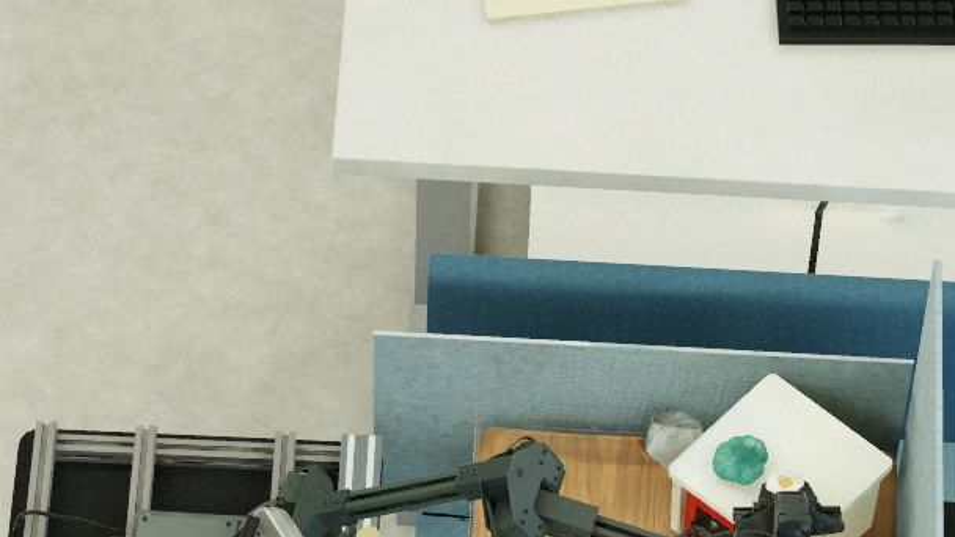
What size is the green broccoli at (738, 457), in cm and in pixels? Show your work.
Physical size: about 4.8 cm
Edge pixels: (714, 452), (764, 464)
Size in pixels = sqrt((764 - 714)^2 + (464 - 452)^2) = 51 px
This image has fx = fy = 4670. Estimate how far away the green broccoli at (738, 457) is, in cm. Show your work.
Distance = focal length * physical size / size in pixels = 4670 * 4.8 / 51 = 439.5 cm
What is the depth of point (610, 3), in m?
4.791
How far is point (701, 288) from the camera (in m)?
4.674
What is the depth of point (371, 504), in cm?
424.9
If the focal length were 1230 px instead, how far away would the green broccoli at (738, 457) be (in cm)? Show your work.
Distance = focal length * physical size / size in pixels = 1230 * 4.8 / 51 = 115.8 cm
